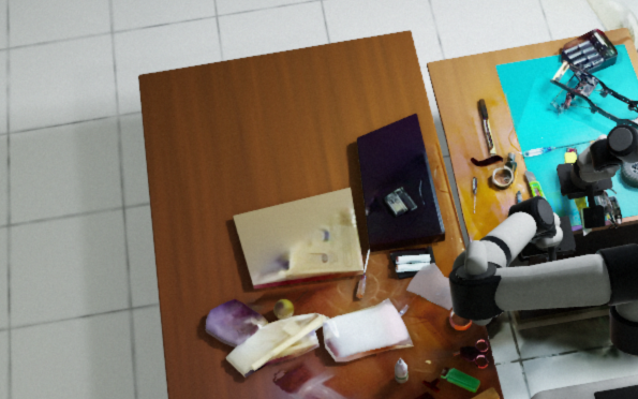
Give an estimate of the distance between the dark rectangular slab at (377, 149) and the point at (438, 202). I need it in feet.
around 0.6 feet
If I drew a straight line from the purple packet at (232, 318) to the point at (566, 179), how long would it be in feet?
around 2.4 feet
How far away from the viewer does the beige rectangular slab at (332, 245) sit in feet?
around 8.5 feet
What depth would a depth sensor at the camera report for the purple packet at (232, 318) in feet?
around 8.3 feet
closest to cam between the dark rectangular slab at (377, 149) and the point at (525, 225)?
the point at (525, 225)
What's the distance from my viewpoint to the point at (353, 268) in feet?
around 8.4 feet
